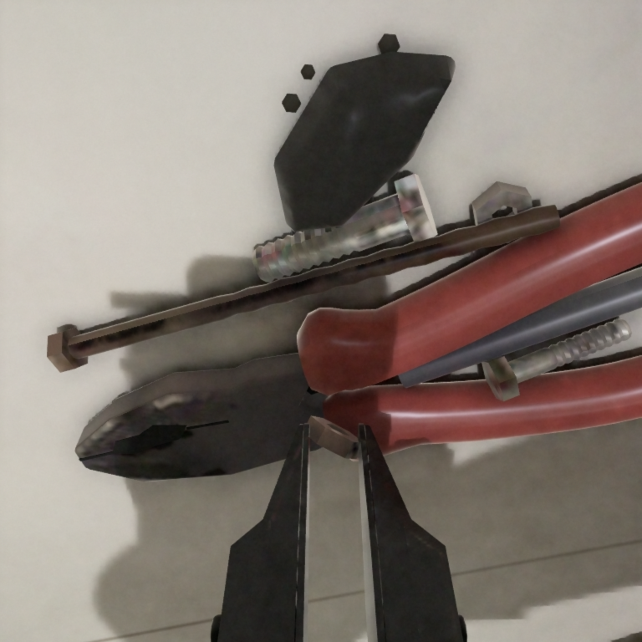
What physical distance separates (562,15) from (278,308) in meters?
0.079

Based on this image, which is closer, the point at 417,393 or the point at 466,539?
the point at 417,393

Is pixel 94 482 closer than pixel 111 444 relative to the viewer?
No

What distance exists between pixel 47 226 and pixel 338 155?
6.6 cm

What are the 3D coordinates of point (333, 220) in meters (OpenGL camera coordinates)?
(0.002, 0.019, -0.105)

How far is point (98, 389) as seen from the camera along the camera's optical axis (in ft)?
0.487

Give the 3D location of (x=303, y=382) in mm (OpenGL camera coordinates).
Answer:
(-4, -14, -133)

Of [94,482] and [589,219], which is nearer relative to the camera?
[589,219]

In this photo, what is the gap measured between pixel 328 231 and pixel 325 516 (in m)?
0.109

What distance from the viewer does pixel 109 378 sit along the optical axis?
14.6 cm

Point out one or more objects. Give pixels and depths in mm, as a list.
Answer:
- red handled pliers (347, 354): 123 mm
- small nut (328, 430): 121 mm
- silver bolt (354, 233): 109 mm
- long rusty screw (141, 329): 126 mm

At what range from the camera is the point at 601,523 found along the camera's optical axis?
187 millimetres

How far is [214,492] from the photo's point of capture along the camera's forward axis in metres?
0.176

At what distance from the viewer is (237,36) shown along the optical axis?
97mm

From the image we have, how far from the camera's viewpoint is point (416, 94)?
0.092 m

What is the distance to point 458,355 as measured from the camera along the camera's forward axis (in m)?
0.131

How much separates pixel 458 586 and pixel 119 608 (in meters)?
0.132

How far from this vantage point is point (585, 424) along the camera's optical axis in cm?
13.7
